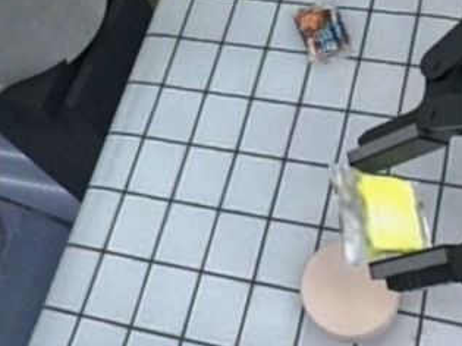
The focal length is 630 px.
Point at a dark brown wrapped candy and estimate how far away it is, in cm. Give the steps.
Location: (329, 30)
Endpoints: (303, 40), (344, 23)
Apparent span = √((344 - 303)² + (40 - 23)²) = 44 px
True span ≈ 3.5 cm
Distance = focal length · true span / apparent span = 630 · 3.5 / 44 = 50.1 cm
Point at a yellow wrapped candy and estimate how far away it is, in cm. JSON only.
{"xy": [363, 225], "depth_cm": 25.9}
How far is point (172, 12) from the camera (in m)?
0.546
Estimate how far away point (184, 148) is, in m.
0.489
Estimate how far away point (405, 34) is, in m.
0.503
